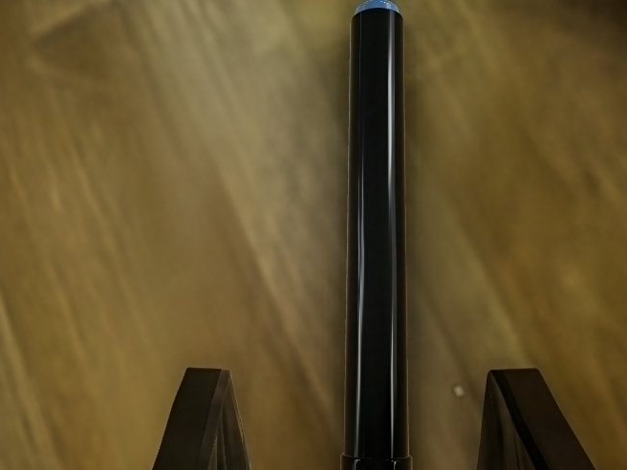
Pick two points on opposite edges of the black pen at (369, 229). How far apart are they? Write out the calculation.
Real span ≈ 1.1 cm
Edges: (347, 229), (406, 229)
Apparent span = 406 − 347 = 59 px
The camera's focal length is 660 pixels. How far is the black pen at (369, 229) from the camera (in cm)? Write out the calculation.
Depth = focal length × real span / apparent span = 660 × 1.1 / 59 = 12.3 cm
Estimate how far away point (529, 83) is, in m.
0.129
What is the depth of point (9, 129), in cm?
14.5
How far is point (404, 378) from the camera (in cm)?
11.7
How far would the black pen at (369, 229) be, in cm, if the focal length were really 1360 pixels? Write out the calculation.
Depth = focal length × real span / apparent span = 1360 × 1.1 / 59 = 25.4 cm
